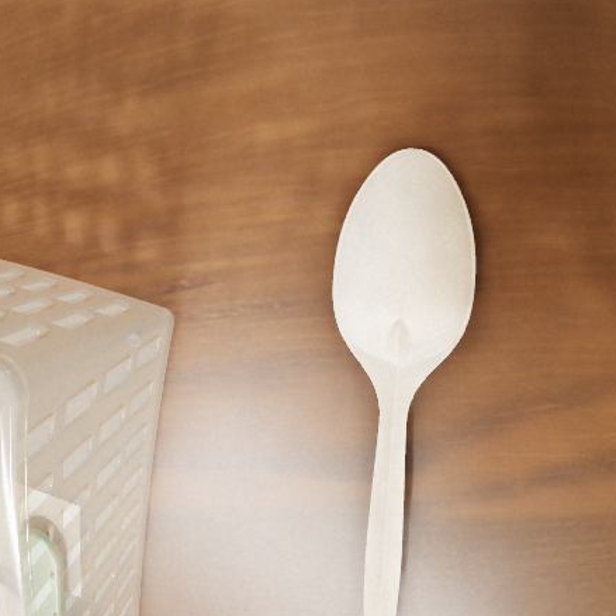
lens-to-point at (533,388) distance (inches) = 6.1
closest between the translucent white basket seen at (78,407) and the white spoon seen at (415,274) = white spoon
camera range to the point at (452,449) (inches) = 6.4
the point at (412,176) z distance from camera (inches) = 5.8
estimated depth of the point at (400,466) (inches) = 6.4
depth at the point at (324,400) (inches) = 6.6
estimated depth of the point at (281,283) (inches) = 6.5
